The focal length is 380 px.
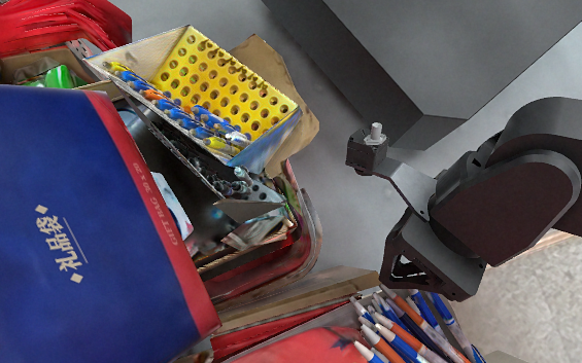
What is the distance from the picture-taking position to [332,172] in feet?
3.037

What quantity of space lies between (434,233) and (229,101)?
300mm

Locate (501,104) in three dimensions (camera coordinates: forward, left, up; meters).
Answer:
(0.983, -0.558, 0.203)

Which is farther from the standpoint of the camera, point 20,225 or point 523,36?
point 523,36

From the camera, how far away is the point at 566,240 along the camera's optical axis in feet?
3.051

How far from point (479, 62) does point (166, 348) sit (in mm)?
720

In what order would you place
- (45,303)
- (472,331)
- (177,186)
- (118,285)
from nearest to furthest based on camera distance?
(45,303)
(118,285)
(177,186)
(472,331)

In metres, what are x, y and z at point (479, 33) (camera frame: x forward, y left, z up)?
(0.737, -0.371, 0.289)

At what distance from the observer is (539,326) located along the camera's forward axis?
0.883m

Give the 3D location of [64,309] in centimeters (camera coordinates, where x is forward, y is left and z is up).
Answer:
(30.9, 18.1, -10.3)

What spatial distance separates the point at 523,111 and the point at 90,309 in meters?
0.362

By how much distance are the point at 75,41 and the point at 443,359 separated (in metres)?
0.893

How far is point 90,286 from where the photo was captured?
0.330m

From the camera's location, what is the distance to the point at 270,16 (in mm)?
1000

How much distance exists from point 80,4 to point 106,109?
0.361 meters

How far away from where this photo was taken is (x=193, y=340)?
0.395m

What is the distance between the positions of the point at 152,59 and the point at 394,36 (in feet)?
1.523

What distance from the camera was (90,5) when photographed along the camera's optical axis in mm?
672

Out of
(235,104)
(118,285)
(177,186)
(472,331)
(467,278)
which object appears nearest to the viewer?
(467,278)

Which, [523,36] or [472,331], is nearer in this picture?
[523,36]

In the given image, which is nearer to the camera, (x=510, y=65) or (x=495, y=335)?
(x=510, y=65)

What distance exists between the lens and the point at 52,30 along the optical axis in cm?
64.3

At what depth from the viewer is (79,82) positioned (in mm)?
651
